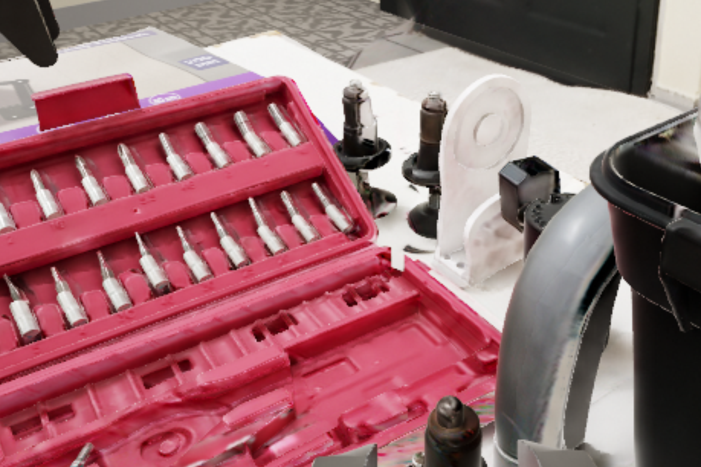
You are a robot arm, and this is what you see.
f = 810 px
[request] Along the line the hand is pointing, how far ahead of the fingertips does the spot at pixel x=26, y=170 lie?
[reply] 0.203m
[request] you need to point at the spot at pixel x=26, y=170 - up or down in your camera picture?
[reply] up
[request] In the wrist view, how should the gripper be shifted to sit in line with the spot at pixel x=347, y=214?
[reply] left by 0.050m, up by 0.063m
[request] how far is the spot at pixel x=26, y=170 off the gripper centerline, left or right?
[reply] left by 0.217m
[request] Please tell me the depth of the spot at pixel x=347, y=214 as seen from the camera.
[reply] 0.466m
